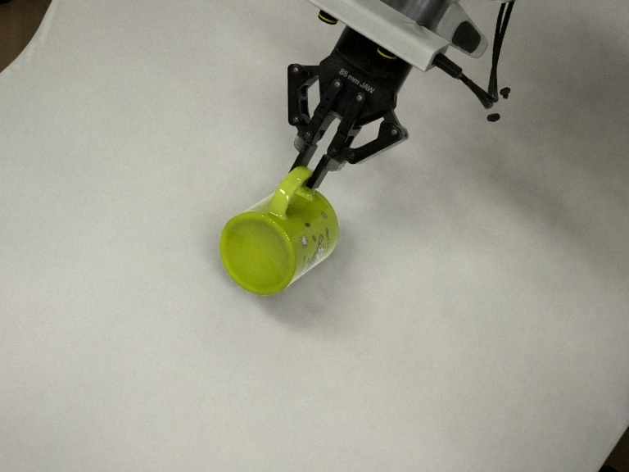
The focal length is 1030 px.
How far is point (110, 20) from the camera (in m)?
1.199
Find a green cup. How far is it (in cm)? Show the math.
Pixel: (289, 218)
Opposite edges: (230, 276), (326, 200)
Size in the image = √((326 - 230)² + (276 - 200)²) = 122 px
Physical size ≈ 12.4 cm
Depth = focal length × physical size / size in the image = 1030 × 12.4 / 122 = 104.7 cm
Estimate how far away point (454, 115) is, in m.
1.157
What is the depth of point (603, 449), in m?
1.005
